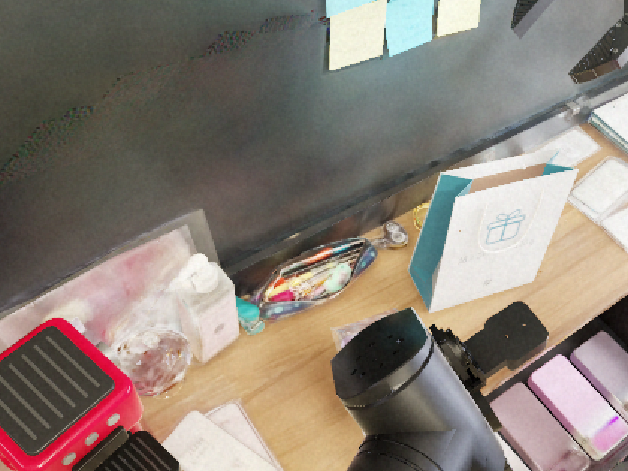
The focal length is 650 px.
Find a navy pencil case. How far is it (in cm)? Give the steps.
Position in the image: (298, 305)
Opposite edges: (300, 252), (321, 303)
Size in the image = √((321 − 300)² + (303 − 252)²) = 55 px
True size ≈ 8.4 cm
Depth = focal length × true size ÷ size in the image = 650 × 8.4 ÷ 55 = 99.3 cm
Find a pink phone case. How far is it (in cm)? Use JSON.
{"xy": [565, 383], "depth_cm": 105.6}
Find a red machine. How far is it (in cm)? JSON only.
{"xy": [79, 422], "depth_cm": 54.9}
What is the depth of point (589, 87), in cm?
126.5
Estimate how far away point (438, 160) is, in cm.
110.2
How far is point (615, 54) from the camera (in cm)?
66.9
